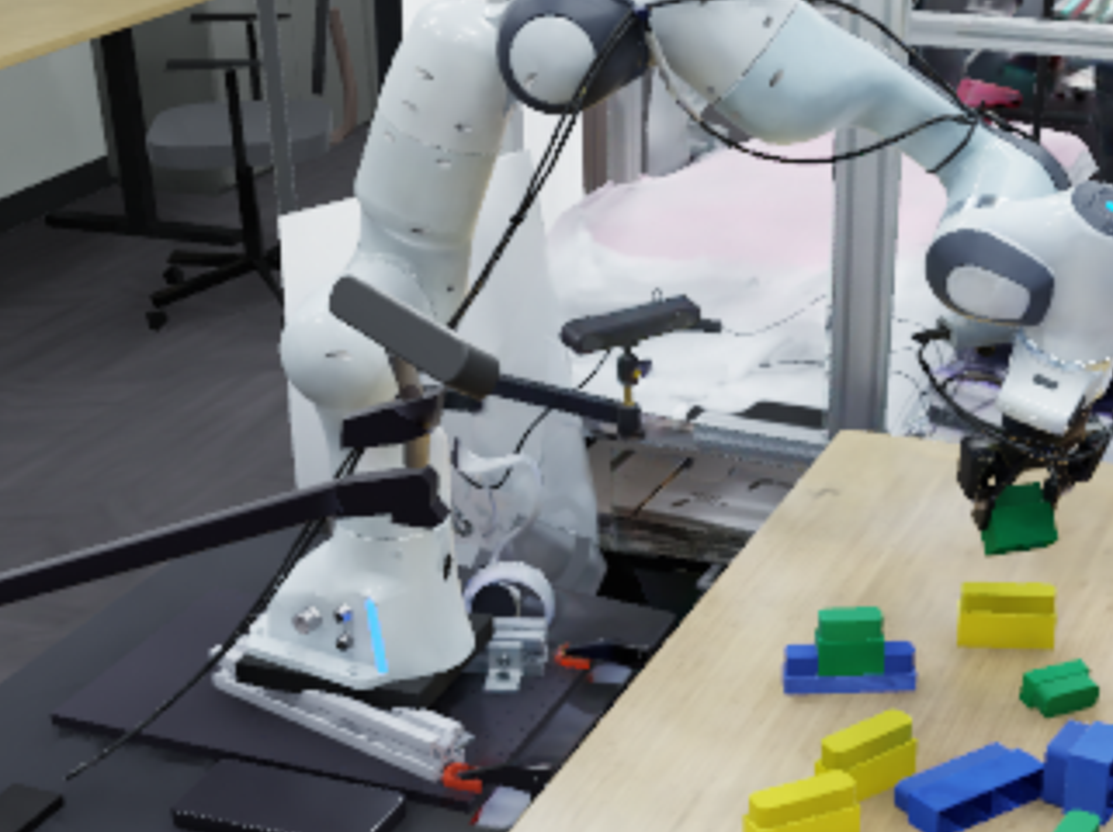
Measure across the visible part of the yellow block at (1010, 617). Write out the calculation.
True size: about 9.7 cm
Opposite edges: (956, 617), (1057, 617)
Size in pixels = 1057 - 956 = 101 px
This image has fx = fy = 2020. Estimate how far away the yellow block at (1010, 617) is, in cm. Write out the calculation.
Distance = focal length * true size / size in pixels = 2020 * 9.7 / 101 = 194.0 cm
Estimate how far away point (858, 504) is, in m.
2.31
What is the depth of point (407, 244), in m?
1.79
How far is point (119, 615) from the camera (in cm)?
222.7
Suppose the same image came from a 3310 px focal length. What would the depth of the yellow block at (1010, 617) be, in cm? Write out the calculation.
Distance = focal length * true size / size in pixels = 3310 * 9.7 / 101 = 317.9 cm
